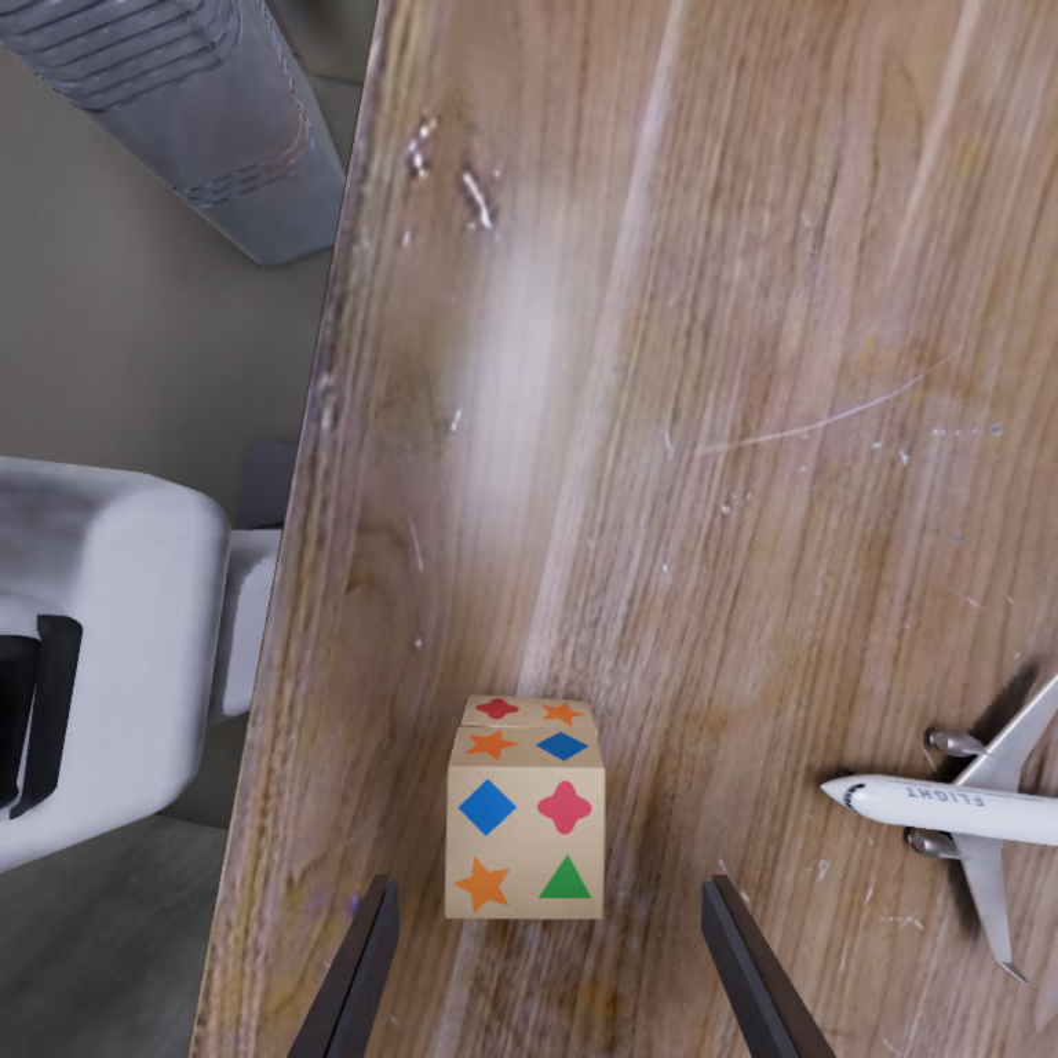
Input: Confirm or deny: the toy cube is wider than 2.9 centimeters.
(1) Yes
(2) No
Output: (1)
